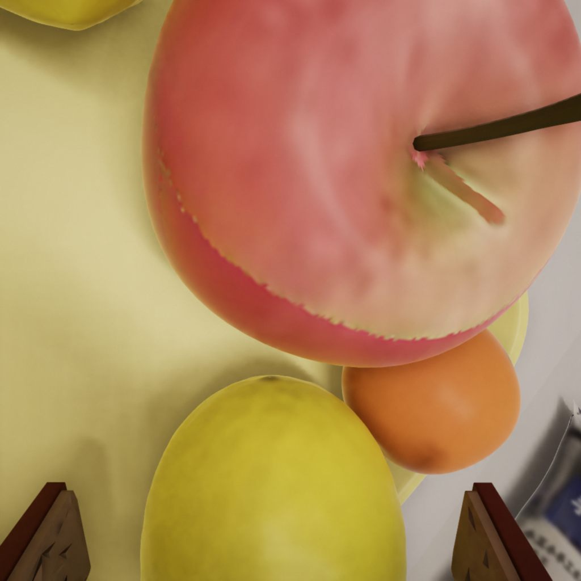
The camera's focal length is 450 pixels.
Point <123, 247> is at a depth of 0.113 m.
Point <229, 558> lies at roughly 0.077 m from the camera.
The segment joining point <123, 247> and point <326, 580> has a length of 0.084 m.
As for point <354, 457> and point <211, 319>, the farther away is point <211, 319>.
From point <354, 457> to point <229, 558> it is 0.029 m.
